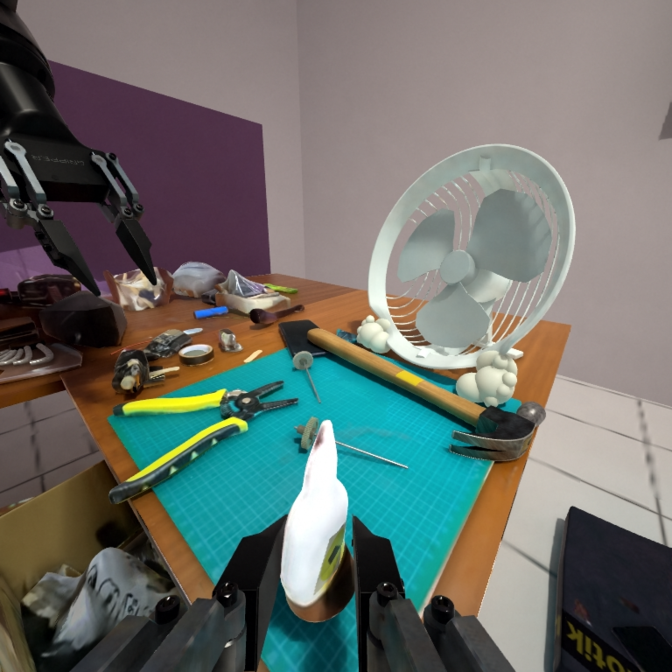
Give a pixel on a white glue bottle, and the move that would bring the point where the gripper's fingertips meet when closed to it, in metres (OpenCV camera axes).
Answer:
(312, 558), offset (-0.001, -0.002, -0.027)

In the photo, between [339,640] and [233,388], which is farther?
[233,388]

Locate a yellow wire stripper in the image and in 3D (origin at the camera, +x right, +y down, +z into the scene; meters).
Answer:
(242, 407), at (-0.093, 0.071, 0.291)

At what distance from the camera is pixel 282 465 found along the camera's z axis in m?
0.231

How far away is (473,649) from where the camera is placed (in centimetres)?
5.4

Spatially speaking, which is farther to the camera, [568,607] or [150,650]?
[568,607]

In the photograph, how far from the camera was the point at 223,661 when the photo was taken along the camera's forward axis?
0.069 metres

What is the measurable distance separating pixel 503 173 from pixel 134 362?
47.2 cm

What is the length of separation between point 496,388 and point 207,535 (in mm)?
274

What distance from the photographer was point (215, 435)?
249mm

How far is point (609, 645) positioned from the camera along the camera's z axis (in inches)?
16.15

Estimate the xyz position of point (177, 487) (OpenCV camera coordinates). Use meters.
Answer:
(-0.115, 0.109, 0.211)

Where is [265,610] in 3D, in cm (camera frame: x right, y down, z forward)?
(-2.1, 8.3, 8.8)

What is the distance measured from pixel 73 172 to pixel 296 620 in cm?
34.5

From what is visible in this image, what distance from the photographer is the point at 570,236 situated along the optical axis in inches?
9.97

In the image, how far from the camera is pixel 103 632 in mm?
268

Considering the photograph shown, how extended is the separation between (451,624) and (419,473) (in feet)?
0.569

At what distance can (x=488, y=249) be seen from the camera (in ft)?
1.142
